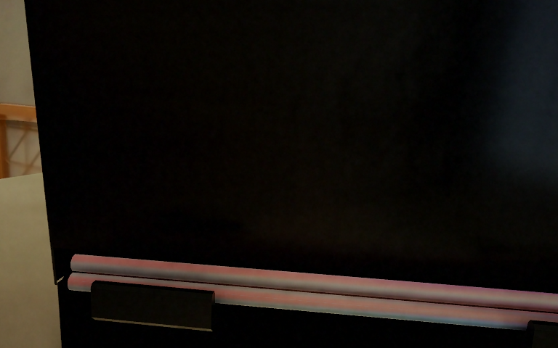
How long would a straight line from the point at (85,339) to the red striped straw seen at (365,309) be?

10.9 cm

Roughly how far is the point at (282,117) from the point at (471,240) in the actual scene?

7.4 cm

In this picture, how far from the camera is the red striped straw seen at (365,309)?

13.7 cm

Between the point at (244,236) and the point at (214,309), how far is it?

2.9 cm

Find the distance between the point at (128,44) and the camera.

14.6 cm

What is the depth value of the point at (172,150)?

15.2 cm

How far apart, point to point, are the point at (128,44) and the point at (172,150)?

3.7 cm

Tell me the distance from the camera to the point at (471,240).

14.8 cm

